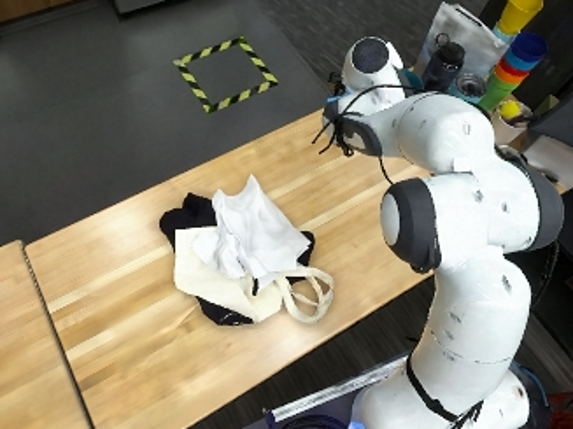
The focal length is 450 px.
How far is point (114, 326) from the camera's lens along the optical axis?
1061 mm

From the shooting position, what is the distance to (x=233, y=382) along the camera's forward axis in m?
1.042

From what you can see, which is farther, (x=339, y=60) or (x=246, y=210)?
(x=339, y=60)

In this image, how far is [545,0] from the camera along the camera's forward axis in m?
1.534

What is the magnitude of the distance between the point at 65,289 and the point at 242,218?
0.479m

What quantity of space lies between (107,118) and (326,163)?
1.704 m

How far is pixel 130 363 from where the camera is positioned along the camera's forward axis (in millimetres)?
1030

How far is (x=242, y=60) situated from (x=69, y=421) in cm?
237.3

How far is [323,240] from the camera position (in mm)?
1225

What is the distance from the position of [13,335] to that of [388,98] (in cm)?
99.9

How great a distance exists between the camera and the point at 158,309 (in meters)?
1.092

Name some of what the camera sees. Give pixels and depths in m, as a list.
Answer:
- white cloth (247, 219): 1.153 m
- black bag (186, 218): 1.163 m
- yellow cup (509, 25): 1.292 m
- white tote bag (190, 281): 1.100 m

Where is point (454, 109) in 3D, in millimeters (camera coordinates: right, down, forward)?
(214, -135, 591)

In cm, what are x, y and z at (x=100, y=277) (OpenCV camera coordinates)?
(-47.5, 16.0, 110.8)

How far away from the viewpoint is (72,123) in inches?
97.31

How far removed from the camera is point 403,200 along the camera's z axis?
55.4cm

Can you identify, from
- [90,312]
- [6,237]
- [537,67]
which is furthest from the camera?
[6,237]

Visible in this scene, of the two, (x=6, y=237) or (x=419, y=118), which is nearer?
(x=419, y=118)
